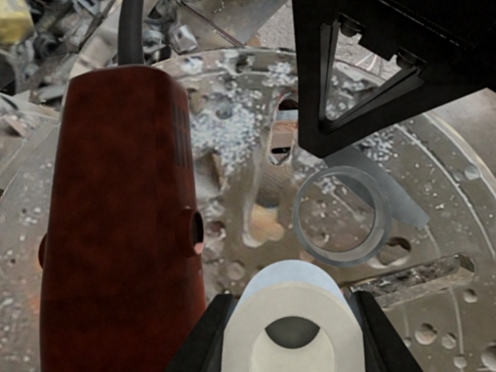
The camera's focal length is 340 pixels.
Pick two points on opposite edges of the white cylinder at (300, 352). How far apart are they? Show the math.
Actual span ≈ 3.2 cm
Edges: (222, 352), (363, 352)
Span in the image = 363 − 222 = 141 px
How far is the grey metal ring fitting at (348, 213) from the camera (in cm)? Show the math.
Actual span ≈ 3.9 cm
Edges: (311, 176), (382, 247)
Span in the image = √((382 − 311)² + (247 − 176)²) = 100 px
Depth = focal length × actual span / span in the image = 340 × 3.9 / 100 = 13.3 cm
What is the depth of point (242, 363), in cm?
7.7
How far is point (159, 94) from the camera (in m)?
0.133
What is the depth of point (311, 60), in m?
0.121
